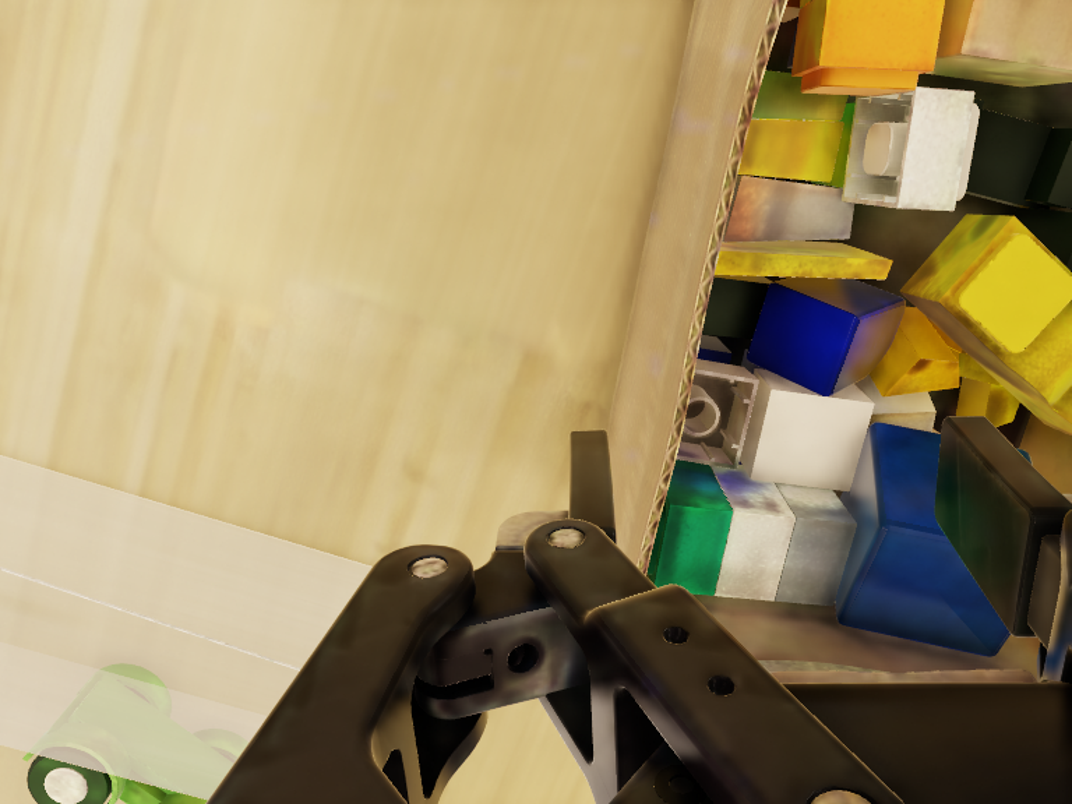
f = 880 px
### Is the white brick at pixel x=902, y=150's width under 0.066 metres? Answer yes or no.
yes

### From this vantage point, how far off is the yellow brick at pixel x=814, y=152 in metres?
0.28

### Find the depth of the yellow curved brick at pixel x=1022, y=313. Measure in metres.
0.26

